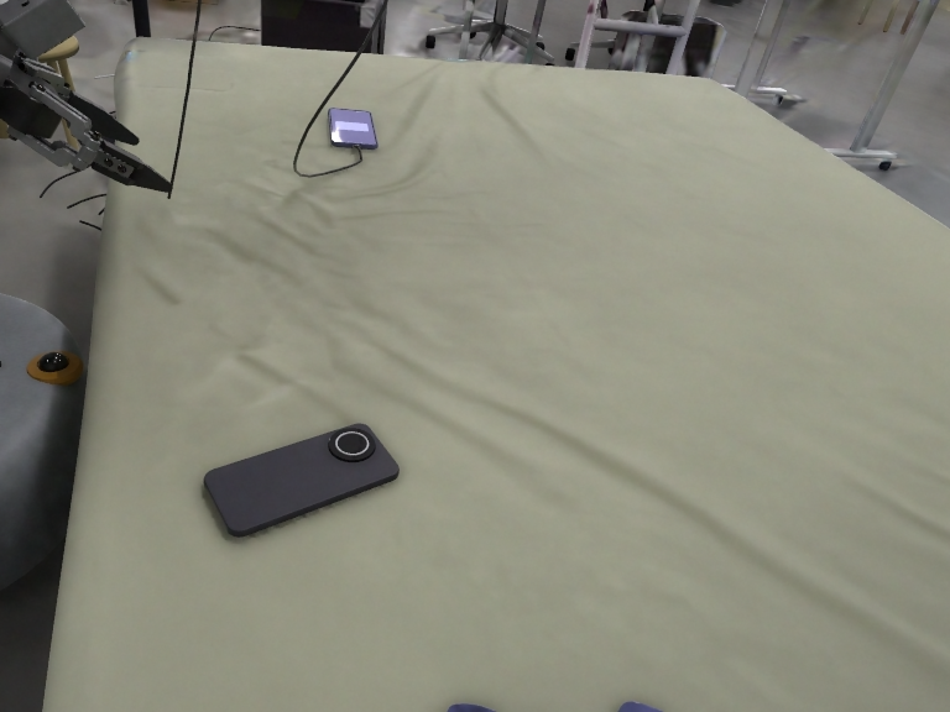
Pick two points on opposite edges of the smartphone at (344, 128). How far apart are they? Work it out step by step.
Physical span: about 8.1 cm
Edges: (329, 127), (374, 130)
Apparent span = sqrt((374 - 329)^2 + (130 - 127)^2) = 45 px
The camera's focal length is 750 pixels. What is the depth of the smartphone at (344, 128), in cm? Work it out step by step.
Distance from the camera = focal length * physical span / apparent span = 750 * 8.1 / 45 = 135.0 cm
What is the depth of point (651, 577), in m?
0.657
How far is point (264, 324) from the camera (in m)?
0.867
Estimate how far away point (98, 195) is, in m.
2.005
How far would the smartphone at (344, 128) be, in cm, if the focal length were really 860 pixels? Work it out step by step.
Distance from the camera = focal length * physical span / apparent span = 860 * 8.1 / 45 = 154.8 cm
